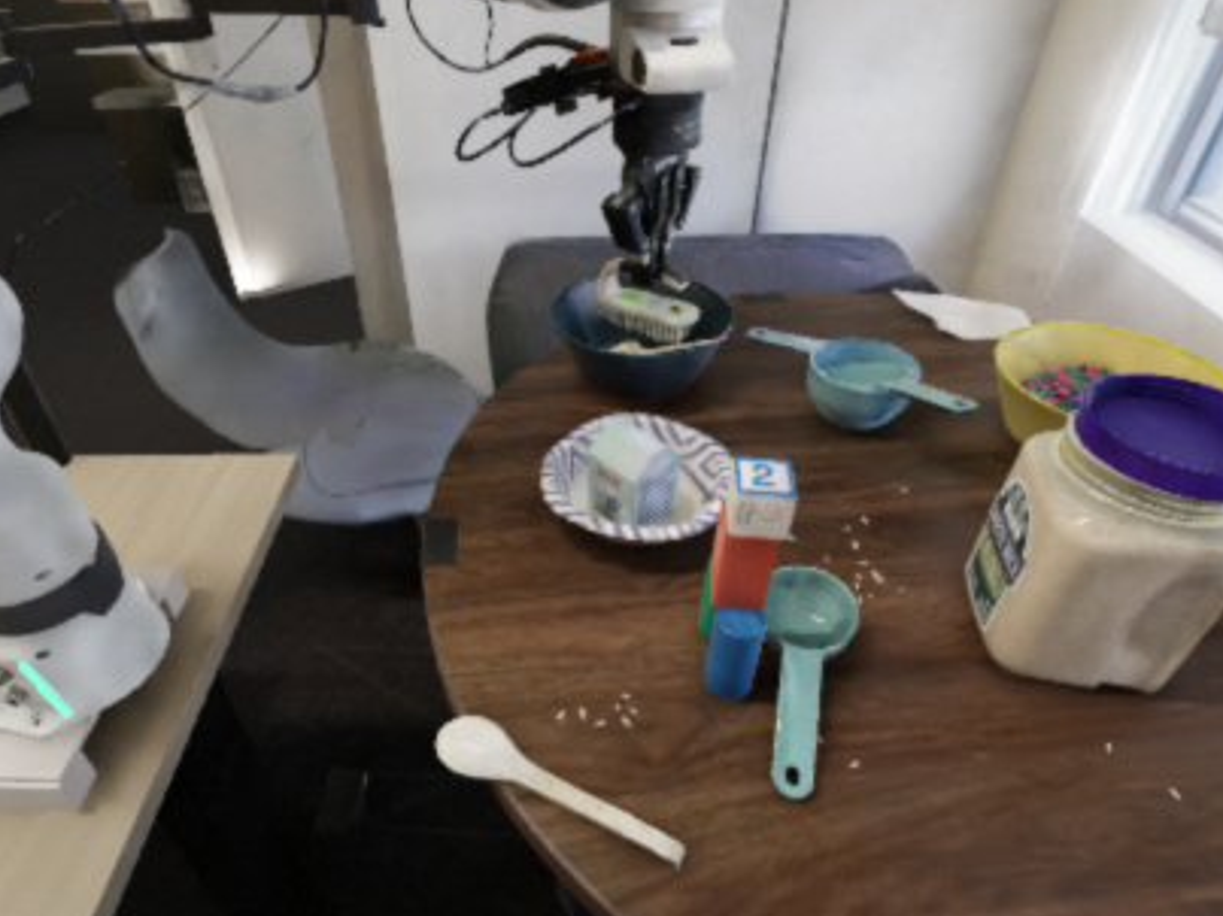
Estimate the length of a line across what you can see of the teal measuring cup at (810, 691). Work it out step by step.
Actual span ~ 14.1 cm
Opposite edges: (810, 567), (810, 788)
Apparent span = 788 - 567 = 221 px
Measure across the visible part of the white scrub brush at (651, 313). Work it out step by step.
Actual span ~ 10.0 cm
Opposite edges: (600, 277), (682, 334)
Apparent span = sqrt((682 - 600)**2 + (334 - 277)**2) = 100 px
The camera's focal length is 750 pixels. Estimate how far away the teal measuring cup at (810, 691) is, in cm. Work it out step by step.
Depth = focal length * actual span / apparent span = 750 * 14.1 / 221 = 47.9 cm
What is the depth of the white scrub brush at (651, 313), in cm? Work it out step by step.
Depth = focal length * actual span / apparent span = 750 * 10.0 / 100 = 75.0 cm
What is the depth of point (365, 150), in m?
1.95
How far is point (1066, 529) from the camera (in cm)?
40.2
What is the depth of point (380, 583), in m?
2.00
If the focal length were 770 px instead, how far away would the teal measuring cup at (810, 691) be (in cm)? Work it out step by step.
Depth = focal length * actual span / apparent span = 770 * 14.1 / 221 = 49.1 cm
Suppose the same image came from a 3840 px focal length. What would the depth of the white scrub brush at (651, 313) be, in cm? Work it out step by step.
Depth = focal length * actual span / apparent span = 3840 * 10.0 / 100 = 384.0 cm
